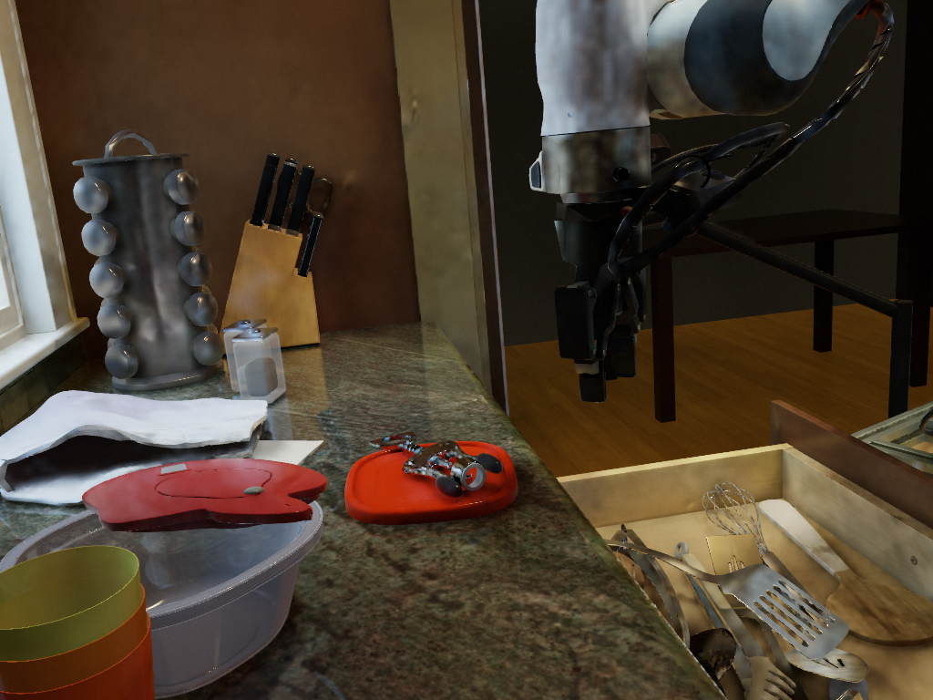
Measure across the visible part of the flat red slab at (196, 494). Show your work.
Actual size ≈ 17.3 cm
Endpoints: (82, 500), (326, 489)
Size in the image = sqrt((326 - 82)^2 + (500 - 489)^2) = 244 px
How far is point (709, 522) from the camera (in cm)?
101.8
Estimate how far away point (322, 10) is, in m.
1.423
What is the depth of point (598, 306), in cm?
68.5
